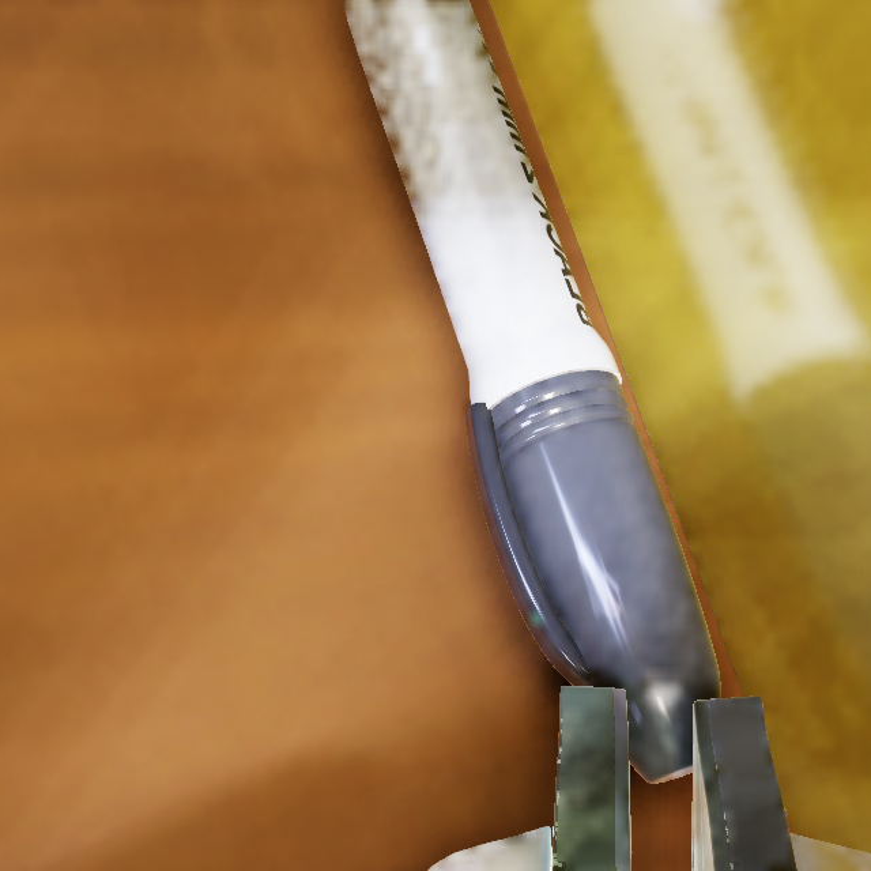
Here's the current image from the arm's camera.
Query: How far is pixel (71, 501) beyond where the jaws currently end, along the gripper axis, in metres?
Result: 0.006 metres
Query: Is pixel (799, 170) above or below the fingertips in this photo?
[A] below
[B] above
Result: [B] above
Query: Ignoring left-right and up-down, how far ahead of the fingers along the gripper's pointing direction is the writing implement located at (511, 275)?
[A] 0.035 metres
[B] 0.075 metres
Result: [A] 0.035 metres
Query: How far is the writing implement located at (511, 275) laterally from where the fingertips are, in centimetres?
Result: 1.7 centimetres left
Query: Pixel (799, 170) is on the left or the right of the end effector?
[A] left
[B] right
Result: [B] right
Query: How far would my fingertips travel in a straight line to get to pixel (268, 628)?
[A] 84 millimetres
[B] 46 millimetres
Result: [B] 46 millimetres
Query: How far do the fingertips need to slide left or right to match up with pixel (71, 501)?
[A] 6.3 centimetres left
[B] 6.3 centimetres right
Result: [A] 6.3 centimetres left
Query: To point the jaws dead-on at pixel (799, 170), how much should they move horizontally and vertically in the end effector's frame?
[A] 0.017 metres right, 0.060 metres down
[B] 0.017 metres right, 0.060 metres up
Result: [B] 0.017 metres right, 0.060 metres up
